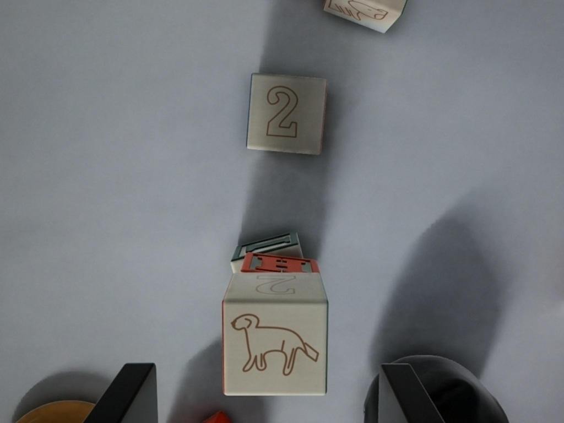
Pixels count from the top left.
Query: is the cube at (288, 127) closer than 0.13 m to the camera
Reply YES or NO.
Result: NO
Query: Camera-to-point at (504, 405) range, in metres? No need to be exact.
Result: 0.24 m
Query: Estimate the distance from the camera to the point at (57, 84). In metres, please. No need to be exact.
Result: 0.22 m
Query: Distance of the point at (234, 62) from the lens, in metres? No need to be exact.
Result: 0.21 m
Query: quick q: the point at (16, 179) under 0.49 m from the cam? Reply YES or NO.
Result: YES
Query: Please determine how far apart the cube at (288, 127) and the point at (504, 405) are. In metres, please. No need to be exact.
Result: 0.18 m
